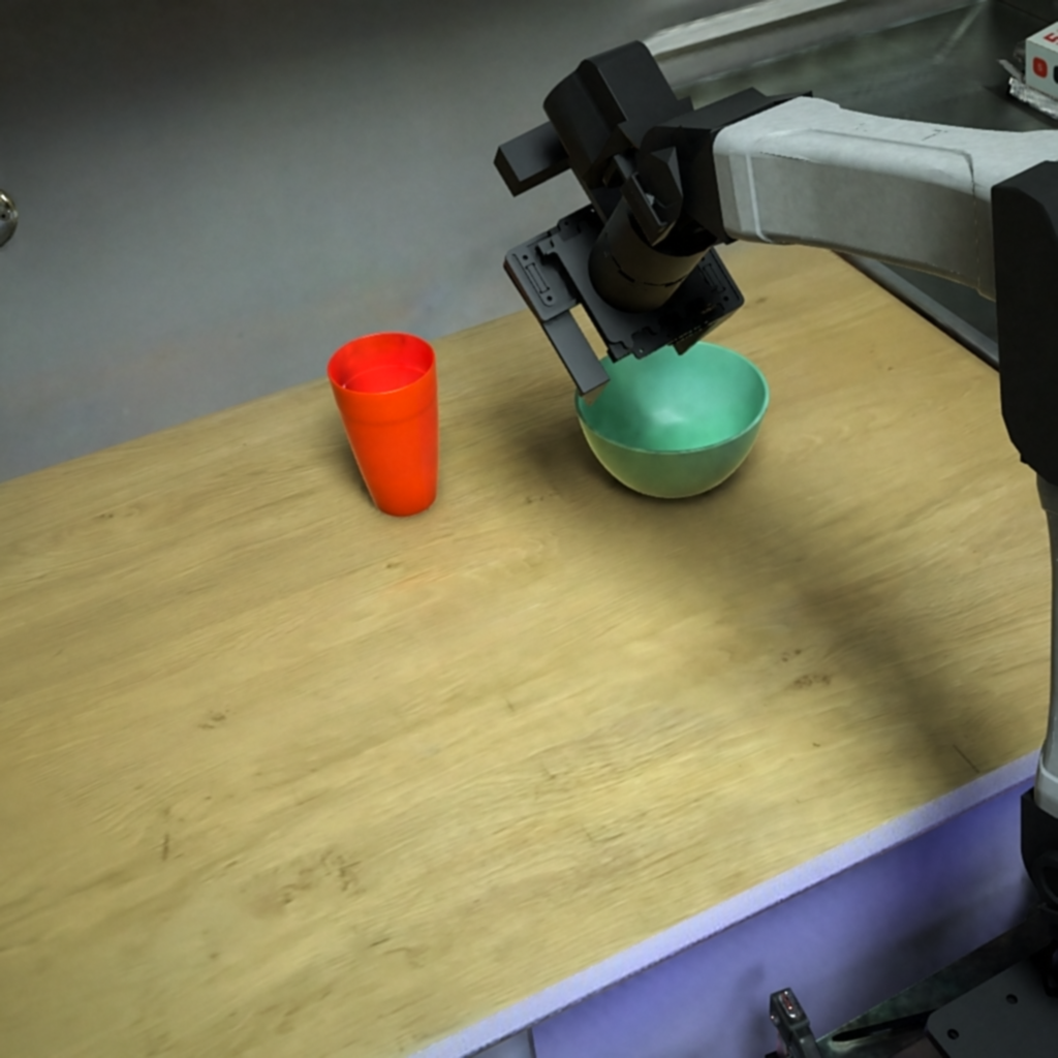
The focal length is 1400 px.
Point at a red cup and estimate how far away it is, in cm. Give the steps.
Position in the image: (397, 399)
Opposite edges: (378, 333), (395, 516)
Apparent span = sqrt((395 - 378)^2 + (516 - 333)^2) = 184 px
True span: about 14.3 cm
Depth = focal length * true span / apparent span = 1400 * 14.3 / 184 = 108.8 cm
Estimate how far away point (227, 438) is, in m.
1.211
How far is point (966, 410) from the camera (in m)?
1.155
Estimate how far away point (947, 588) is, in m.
1.002
